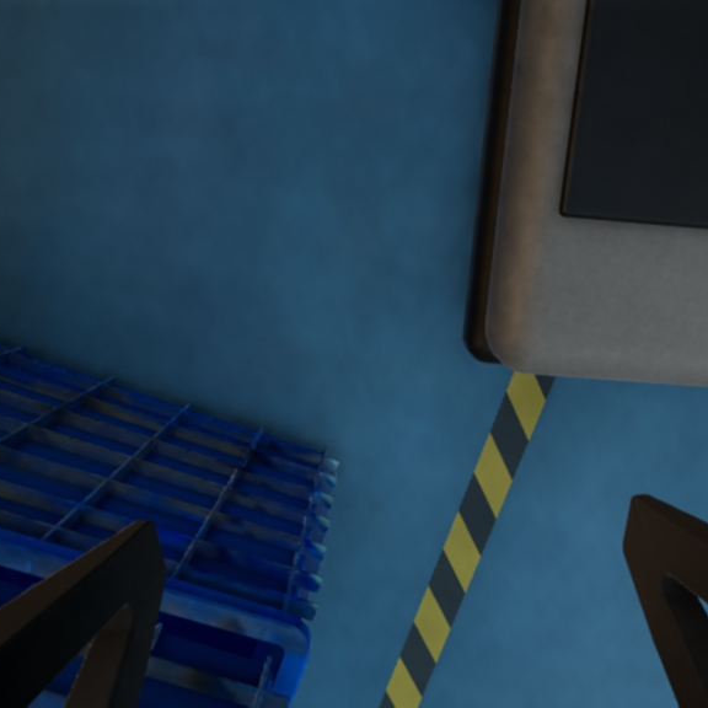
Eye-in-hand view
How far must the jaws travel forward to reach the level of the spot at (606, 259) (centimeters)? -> 36.2 centimeters
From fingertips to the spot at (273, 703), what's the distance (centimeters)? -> 29.7 centimeters
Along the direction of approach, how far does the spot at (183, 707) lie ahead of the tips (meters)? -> 0.130 meters
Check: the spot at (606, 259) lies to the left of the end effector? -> no
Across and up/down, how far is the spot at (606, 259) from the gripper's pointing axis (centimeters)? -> right 19.0 centimeters and down 5.2 centimeters
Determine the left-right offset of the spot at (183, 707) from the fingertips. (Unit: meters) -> left 0.113 meters
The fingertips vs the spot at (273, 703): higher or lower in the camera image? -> higher
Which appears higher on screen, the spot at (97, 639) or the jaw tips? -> the jaw tips
